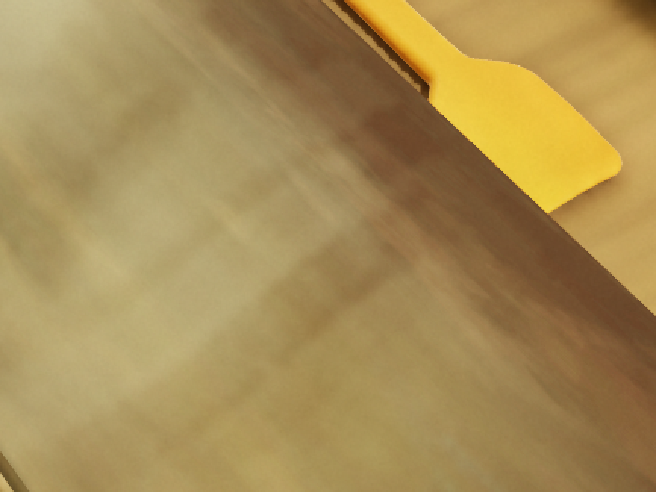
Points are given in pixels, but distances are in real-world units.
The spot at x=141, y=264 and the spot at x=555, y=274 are 20.8 cm apart.
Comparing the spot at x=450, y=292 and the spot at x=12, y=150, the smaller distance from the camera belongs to the spot at x=12, y=150.
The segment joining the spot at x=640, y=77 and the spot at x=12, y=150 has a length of 49.4 cm.
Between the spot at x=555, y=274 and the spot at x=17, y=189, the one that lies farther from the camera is the spot at x=555, y=274.
